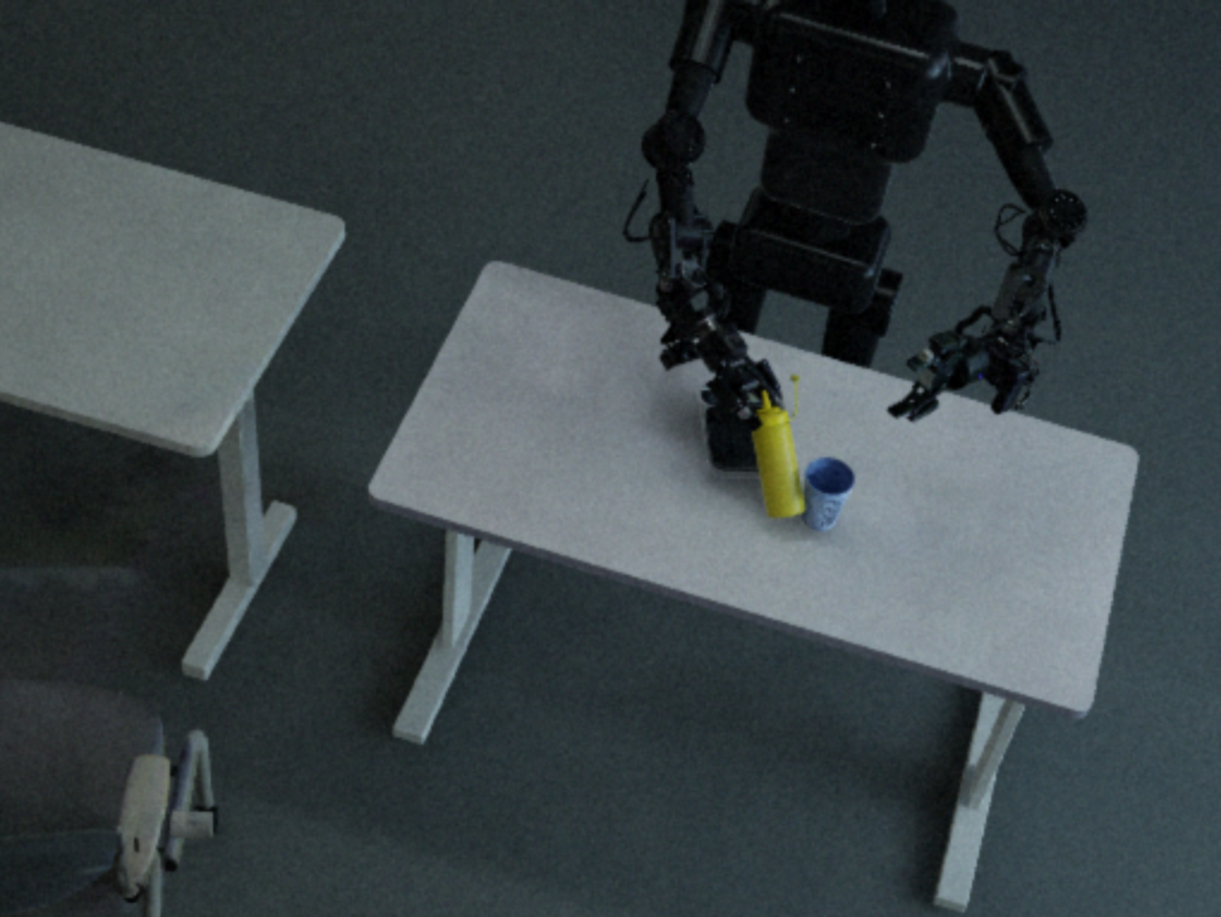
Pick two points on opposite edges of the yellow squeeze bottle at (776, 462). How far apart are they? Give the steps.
Real size ≈ 14.6 cm
Opposite edges: (770, 427), (787, 516)
Size in the image = √((787 - 770)² + (516 - 427)²) = 91 px
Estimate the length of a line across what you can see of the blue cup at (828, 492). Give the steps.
Real size ≈ 11.6 cm
Opposite edges: (828, 457), (828, 529)
Size in the image = 529 - 457 = 72 px
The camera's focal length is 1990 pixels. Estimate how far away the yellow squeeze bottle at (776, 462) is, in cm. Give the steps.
Distance from the camera = focal length · real size / size in the image = 1990 · 14.6 / 91 = 319.3 cm
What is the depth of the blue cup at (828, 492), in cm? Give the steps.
Distance from the camera = focal length · real size / size in the image = 1990 · 11.6 / 72 = 320.6 cm
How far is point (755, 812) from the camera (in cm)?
379.8
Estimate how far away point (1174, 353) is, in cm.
475.8
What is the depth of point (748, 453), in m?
3.31
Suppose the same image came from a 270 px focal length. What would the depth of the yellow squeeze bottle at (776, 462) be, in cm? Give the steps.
Distance from the camera = focal length · real size / size in the image = 270 · 14.6 / 91 = 43.3 cm
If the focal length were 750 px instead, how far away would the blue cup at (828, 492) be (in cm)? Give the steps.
Distance from the camera = focal length · real size / size in the image = 750 · 11.6 / 72 = 120.8 cm
